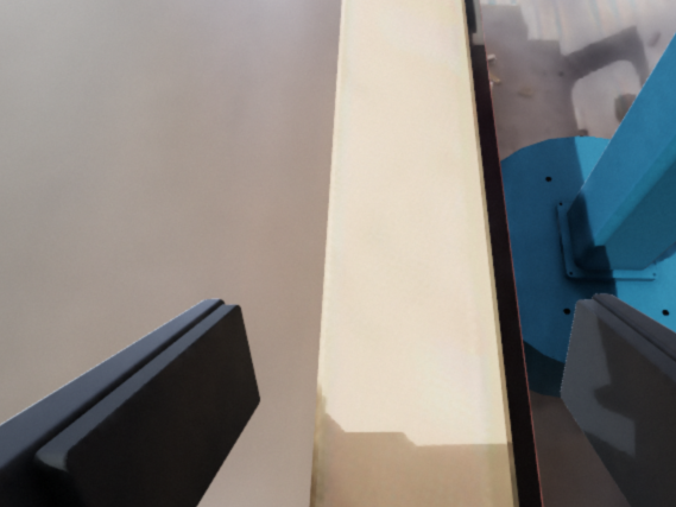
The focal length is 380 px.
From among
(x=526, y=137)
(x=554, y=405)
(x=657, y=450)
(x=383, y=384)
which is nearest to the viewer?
(x=657, y=450)

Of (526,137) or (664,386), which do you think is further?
(526,137)

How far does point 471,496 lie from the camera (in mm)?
50

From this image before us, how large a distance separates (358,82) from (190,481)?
0.09 meters

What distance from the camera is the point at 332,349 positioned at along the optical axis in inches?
2.66

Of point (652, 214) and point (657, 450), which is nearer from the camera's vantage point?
point (657, 450)

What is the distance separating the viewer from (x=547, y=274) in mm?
666

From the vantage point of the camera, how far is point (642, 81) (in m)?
1.28

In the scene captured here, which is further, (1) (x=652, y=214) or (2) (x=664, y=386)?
(1) (x=652, y=214)

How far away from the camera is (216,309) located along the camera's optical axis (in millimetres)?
74

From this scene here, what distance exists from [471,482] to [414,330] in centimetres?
2.8

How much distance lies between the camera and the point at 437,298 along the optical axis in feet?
0.23

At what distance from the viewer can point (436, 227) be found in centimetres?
7.7

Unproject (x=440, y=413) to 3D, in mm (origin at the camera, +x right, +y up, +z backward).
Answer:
(18, -27, -58)

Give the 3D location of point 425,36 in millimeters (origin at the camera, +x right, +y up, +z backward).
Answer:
(26, 53, -108)

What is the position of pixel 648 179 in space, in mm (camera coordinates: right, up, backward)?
(421, 97, -460)

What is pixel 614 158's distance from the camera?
0.55m

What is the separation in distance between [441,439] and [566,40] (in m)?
1.81

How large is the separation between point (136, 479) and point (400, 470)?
35mm

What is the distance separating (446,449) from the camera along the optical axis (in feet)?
0.18

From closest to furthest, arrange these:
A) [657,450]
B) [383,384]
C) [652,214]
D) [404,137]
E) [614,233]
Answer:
[657,450]
[383,384]
[404,137]
[652,214]
[614,233]

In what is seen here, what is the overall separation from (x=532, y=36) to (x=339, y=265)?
1776mm

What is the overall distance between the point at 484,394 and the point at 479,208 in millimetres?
39
